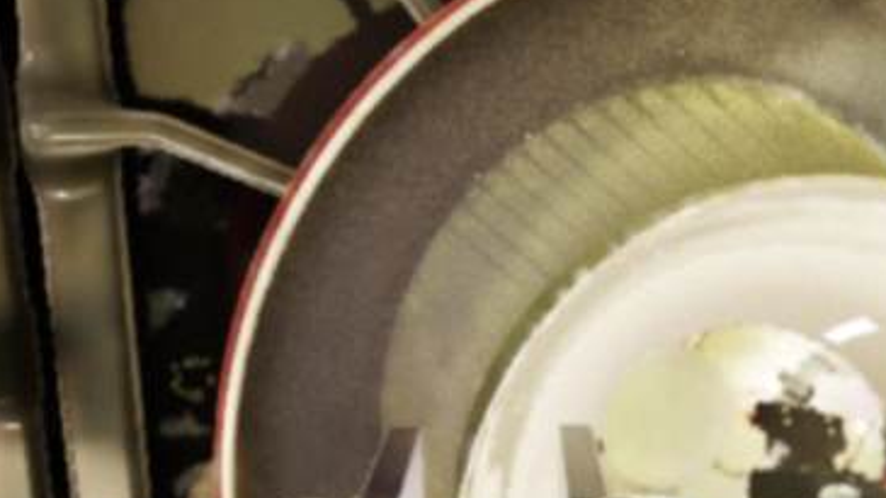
Check the distance from my fingertips to the spot at column 479, row 234.
A: 89 mm B: 54 mm
B
